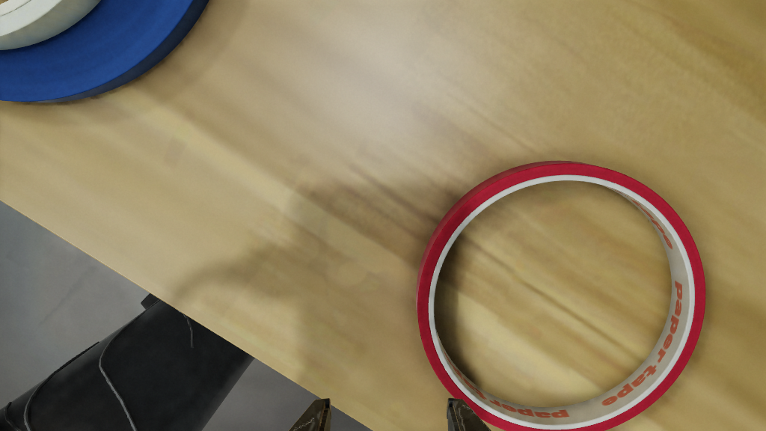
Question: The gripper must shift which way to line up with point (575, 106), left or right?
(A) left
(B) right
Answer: (B)

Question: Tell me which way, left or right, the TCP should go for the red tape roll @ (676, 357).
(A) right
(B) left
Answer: (A)

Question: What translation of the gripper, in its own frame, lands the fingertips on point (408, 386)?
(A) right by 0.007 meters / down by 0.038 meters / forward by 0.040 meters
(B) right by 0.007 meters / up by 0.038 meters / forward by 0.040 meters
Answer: (A)

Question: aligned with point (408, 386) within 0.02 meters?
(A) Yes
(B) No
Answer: (B)

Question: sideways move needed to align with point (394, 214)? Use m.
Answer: right by 0.002 meters

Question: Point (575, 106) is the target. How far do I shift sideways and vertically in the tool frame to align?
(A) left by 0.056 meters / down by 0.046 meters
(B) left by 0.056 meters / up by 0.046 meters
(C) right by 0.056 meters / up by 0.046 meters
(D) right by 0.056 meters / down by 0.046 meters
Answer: (C)

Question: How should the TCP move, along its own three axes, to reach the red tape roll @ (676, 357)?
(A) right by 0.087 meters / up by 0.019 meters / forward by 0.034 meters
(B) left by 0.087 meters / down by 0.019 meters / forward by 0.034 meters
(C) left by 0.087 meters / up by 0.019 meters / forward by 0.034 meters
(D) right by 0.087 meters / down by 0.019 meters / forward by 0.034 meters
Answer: (D)

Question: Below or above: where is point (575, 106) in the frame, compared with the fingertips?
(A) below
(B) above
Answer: (B)

